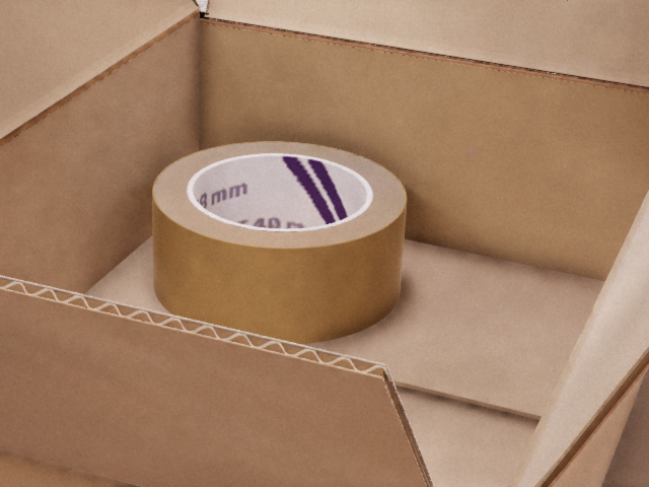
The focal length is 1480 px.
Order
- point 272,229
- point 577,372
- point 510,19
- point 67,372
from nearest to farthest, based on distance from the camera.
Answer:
point 67,372 < point 577,372 < point 272,229 < point 510,19

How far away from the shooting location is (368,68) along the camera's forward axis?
27.21 inches

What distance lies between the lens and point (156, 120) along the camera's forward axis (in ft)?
2.269

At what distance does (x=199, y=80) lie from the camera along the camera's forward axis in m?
0.728

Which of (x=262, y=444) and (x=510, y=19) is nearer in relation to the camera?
(x=262, y=444)

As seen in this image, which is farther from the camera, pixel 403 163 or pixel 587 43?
pixel 403 163

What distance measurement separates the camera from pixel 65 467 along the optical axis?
1.278 ft

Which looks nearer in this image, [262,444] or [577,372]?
[262,444]

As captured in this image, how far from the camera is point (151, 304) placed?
2.139 feet

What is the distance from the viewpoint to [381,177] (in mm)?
674

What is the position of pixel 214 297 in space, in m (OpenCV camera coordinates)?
(-0.046, 0.023, 0.623)

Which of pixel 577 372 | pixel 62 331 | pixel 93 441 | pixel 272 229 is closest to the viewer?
pixel 62 331

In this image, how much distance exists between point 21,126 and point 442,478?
21.3 cm

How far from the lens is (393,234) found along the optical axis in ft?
2.088

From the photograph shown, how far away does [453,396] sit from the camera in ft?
1.960

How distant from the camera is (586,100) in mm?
658

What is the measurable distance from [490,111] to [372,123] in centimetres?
5.9

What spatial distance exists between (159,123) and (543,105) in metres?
0.178

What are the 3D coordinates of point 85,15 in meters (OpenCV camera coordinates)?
(-0.103, -0.098, 0.636)

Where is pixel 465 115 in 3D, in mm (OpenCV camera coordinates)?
(65, -59, 682)

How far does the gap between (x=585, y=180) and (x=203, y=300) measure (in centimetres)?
18.4

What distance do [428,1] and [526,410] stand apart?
0.202m

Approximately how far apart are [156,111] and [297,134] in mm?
72
